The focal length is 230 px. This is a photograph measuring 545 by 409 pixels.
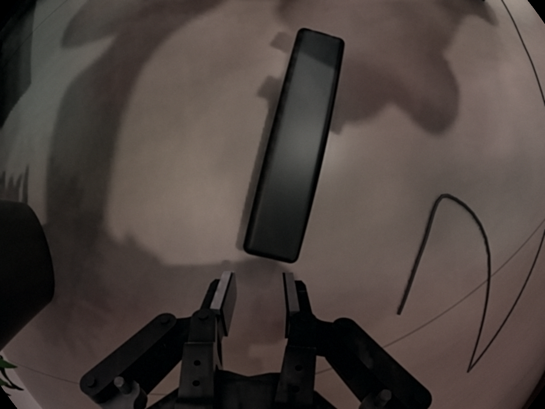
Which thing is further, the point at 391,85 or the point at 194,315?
the point at 391,85

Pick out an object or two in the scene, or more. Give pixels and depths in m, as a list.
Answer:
- power brick (268, 220): 0.145 m

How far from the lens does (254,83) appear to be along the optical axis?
0.226m

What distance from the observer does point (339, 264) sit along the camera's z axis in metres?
0.240

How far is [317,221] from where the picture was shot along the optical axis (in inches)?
9.31

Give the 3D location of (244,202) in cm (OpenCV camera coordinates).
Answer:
(-3.0, -0.2, 23.4)

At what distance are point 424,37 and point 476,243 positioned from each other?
328 millimetres

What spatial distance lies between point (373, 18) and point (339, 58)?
0.660 ft

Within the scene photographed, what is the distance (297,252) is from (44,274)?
388 millimetres

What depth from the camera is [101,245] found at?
23.4cm

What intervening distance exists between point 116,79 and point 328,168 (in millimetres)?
301

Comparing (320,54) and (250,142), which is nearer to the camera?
(320,54)

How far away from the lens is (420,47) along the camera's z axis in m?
0.224

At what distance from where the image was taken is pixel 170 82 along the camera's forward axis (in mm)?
224

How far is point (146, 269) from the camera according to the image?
23.7 centimetres

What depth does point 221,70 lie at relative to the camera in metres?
0.224

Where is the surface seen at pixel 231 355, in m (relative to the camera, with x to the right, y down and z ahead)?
(-0.054, 0.197, 0.246)

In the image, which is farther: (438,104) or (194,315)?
(438,104)
